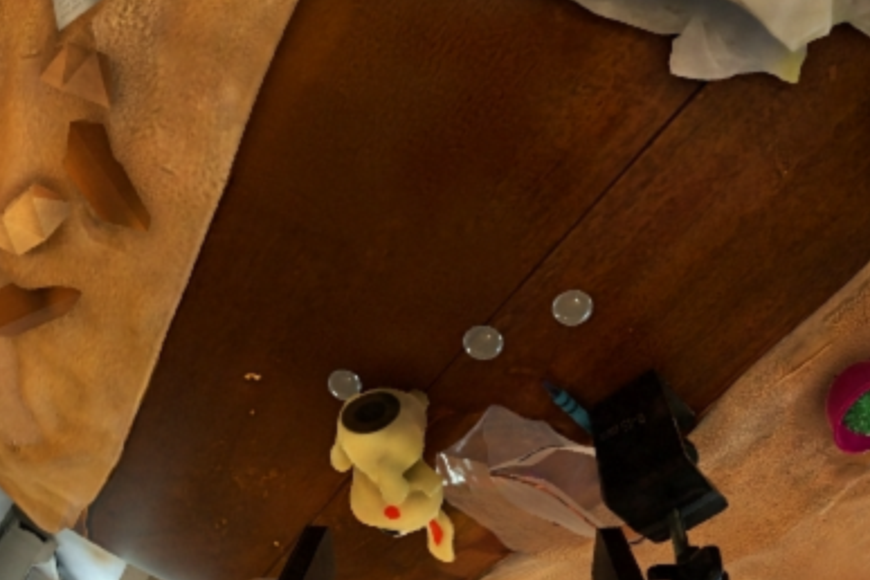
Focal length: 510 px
Q1. If I wanted my jaws lined up with the yellow toy, how far would I slide sideways?
A1. left: 35 mm

Q2. If I wanted my jaws lined up with the black clamp at (668,506), how far would I slide sideways?
A2. right: 100 mm

Q3. If I wanted my jaws lined up with the light wooden zigzag block at (25,210), how far would I slide sideways?
A3. left: 239 mm

Q4. If I wanted my jaws lined up with the spot at (356,506), how far would I slide sideways?
A4. left: 64 mm

Q5. If I wanted my jaws lined up with the spot at (315,230), how far would I slide sideways?
A5. left: 71 mm

Q6. Looking through the wrist camera, do I go up or down to face the light wooden zigzag block at (25,210) head-on?
A6. up

Q7. Distance the end effector must still advance to come level with the black clamp at (668,506)?
A7. 58 mm

